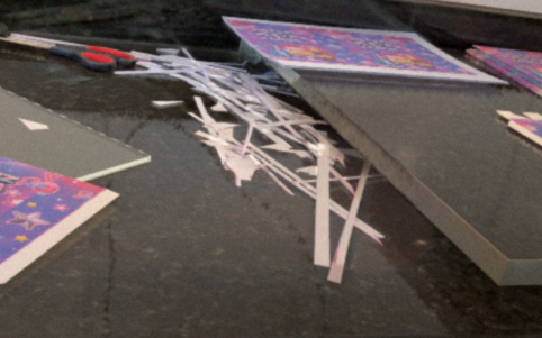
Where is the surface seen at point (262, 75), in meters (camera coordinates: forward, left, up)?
(1.033, 0.011, 0.117)

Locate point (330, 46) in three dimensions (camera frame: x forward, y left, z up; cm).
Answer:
(104.1, -7.4, 15.4)

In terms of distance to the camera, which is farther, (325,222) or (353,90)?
(353,90)

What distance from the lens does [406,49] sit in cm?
110.5

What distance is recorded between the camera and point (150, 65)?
98.5 centimetres

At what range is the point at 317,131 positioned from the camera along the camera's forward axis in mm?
848

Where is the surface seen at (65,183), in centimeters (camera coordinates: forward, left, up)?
(62.6, 15.6, -1.1)

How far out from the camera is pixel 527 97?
1.003m

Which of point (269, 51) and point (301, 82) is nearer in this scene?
point (301, 82)

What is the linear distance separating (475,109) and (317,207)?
0.310m

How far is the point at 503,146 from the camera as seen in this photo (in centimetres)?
79.7

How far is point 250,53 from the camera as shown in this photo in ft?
3.432

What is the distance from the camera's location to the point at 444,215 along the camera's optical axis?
63.0cm

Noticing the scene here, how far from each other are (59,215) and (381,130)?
1.073 ft

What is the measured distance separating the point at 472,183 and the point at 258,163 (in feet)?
0.634

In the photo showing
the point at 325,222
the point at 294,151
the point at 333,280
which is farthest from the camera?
the point at 294,151

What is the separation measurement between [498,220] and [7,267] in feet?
1.159

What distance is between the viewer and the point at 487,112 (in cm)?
90.2

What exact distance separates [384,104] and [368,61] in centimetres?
15.8

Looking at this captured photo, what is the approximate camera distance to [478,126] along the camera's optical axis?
84.6cm

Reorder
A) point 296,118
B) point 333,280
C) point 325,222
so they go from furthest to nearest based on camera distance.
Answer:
point 296,118 → point 325,222 → point 333,280

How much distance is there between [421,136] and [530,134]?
0.133 meters

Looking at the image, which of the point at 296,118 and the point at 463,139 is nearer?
the point at 463,139
